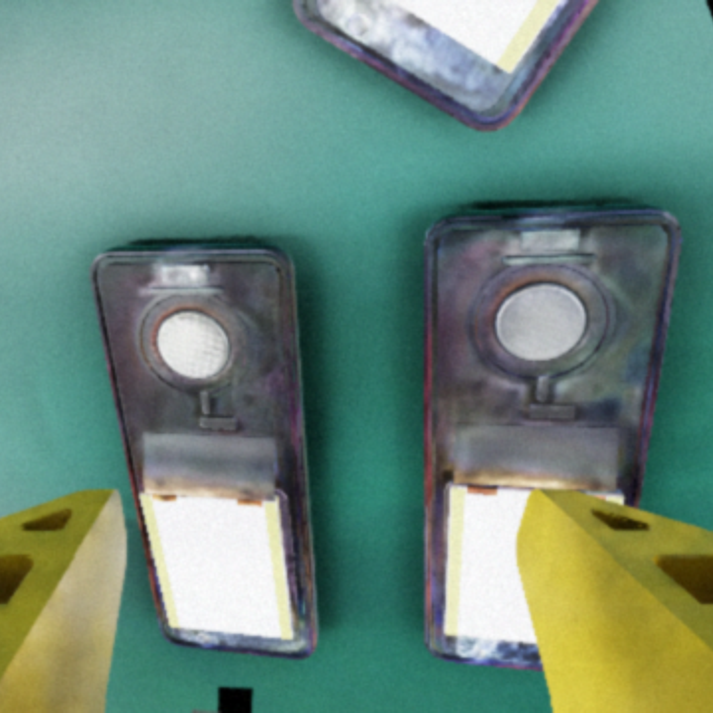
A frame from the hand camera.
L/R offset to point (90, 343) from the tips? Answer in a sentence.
To line the gripper up with point (90, 343), it needs to move 5.2 cm to the left.
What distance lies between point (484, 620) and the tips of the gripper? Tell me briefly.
Distance from the fingertips to point (484, 620): 9.3 cm.
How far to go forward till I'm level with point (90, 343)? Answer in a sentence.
The fingertips would draw level with point (90, 343) after a forward move of 7.6 cm.
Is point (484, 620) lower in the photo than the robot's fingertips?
Yes.
